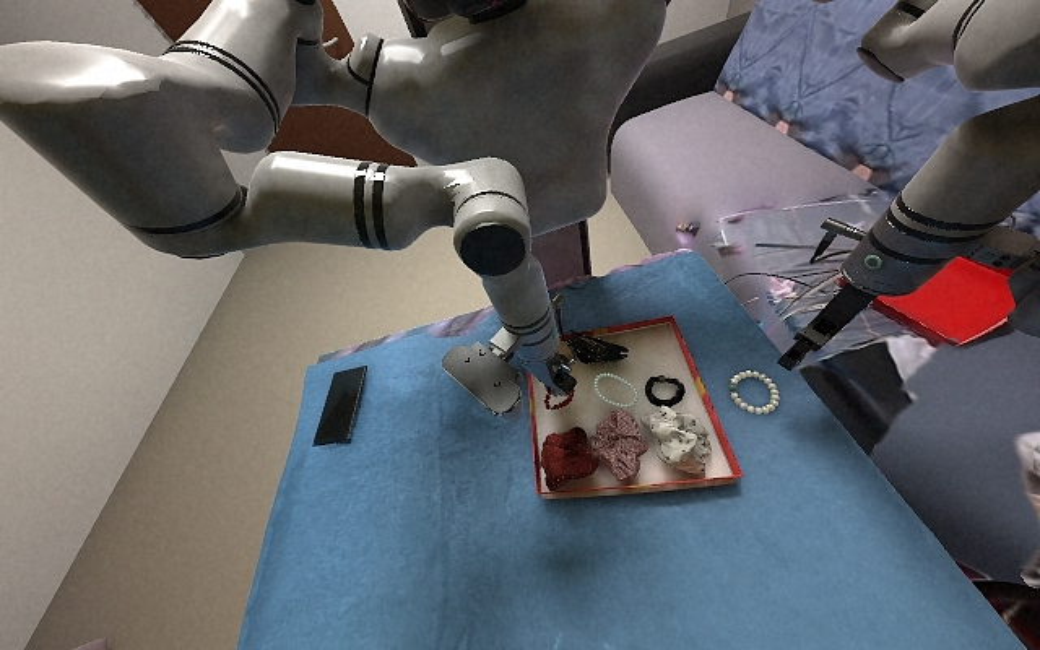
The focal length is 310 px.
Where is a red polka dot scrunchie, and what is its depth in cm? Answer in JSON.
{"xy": [559, 452], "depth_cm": 44.8}
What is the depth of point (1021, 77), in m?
0.162
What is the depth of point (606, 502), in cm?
44.6
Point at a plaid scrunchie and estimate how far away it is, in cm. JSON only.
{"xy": [615, 454], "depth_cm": 44.4}
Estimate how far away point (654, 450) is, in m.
0.463
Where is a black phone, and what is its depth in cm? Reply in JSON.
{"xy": [338, 400], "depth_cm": 64.8}
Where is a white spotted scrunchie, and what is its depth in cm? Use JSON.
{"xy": [683, 454], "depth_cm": 40.4}
